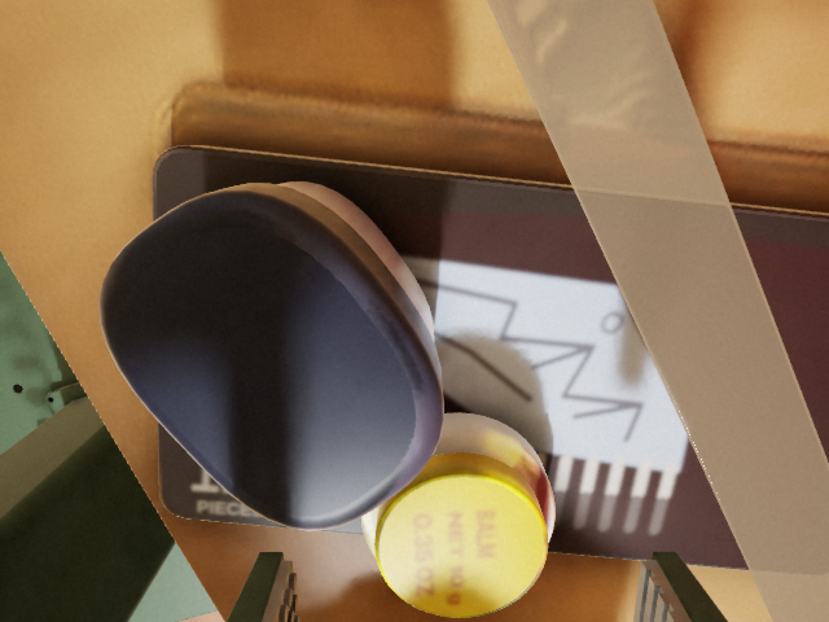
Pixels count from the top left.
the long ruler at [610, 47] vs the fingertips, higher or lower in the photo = higher
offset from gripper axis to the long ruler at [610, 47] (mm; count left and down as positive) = (-31, -110)
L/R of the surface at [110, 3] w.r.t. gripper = left
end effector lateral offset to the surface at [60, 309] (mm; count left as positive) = +107
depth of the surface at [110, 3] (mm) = 135
